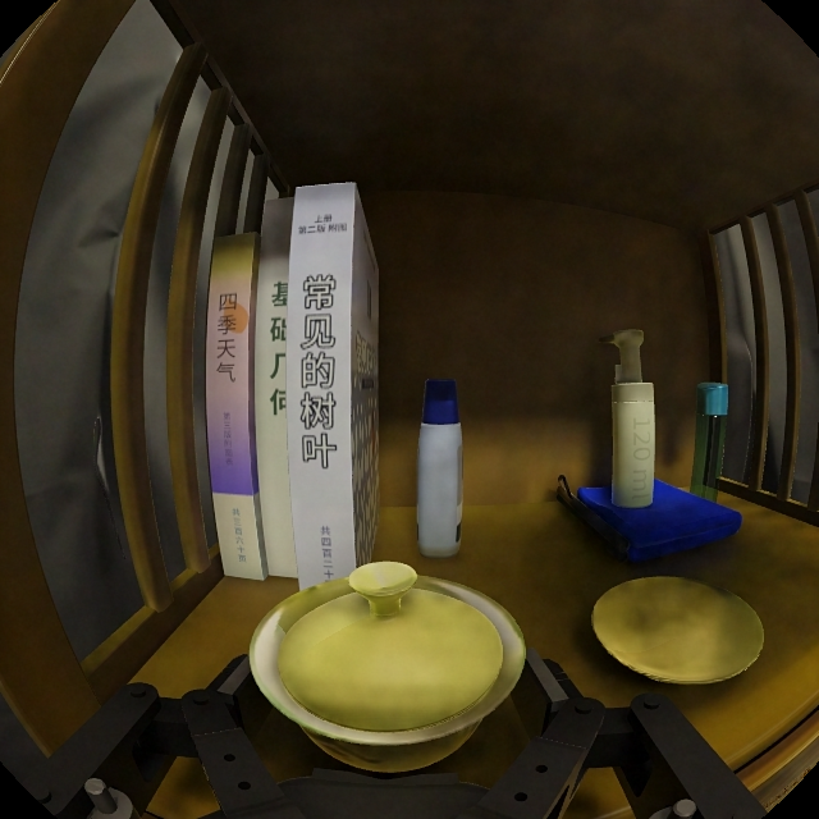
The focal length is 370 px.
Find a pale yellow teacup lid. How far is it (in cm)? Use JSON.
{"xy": [367, 664], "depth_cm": 8.4}
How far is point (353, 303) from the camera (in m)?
0.190
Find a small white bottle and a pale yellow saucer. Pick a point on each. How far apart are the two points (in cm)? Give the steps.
Small white bottle: at (437, 543), depth ≈ 26.7 cm
Pale yellow saucer: at (692, 621), depth ≈ 13.7 cm
Offset across the image ≈ 13.3 cm
Depth offset = 26.7 − 13.7 = 13.0 cm
Straight-line distance = √(offset across the image² + depth offset²) = √(13.3² + 13.0²) = 18.6 cm
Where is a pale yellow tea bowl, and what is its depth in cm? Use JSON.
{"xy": [453, 736], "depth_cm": 7.5}
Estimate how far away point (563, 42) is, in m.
0.138
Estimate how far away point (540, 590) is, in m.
0.214
